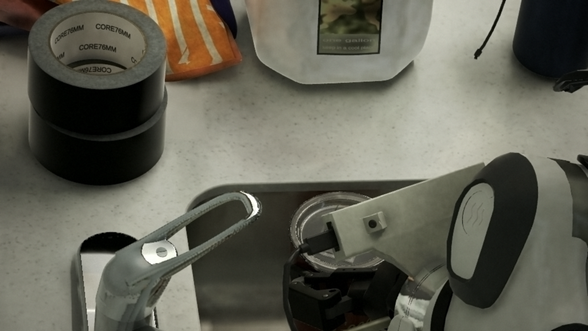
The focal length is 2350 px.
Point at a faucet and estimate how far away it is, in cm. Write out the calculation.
Location: (127, 289)
Edges: (100, 311), (237, 190)
Apparent size = sqrt((237 - 100)^2 + (311 - 190)^2) = 183 px
Actual size: about 13.4 cm
Distance from the camera = focal length * actual size / apparent size = 2350 * 13.4 / 183 = 172.1 cm
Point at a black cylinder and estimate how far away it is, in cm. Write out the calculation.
Location: (88, 149)
Edges: (30, 147), (165, 131)
Apparent size = sqrt((165 - 30)^2 + (147 - 131)^2) = 136 px
Actual size: about 11.2 cm
Distance from the camera = focal length * actual size / apparent size = 2350 * 11.2 / 136 = 193.5 cm
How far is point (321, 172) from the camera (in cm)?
196.2
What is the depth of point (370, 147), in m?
1.991
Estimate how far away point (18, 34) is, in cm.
205.0
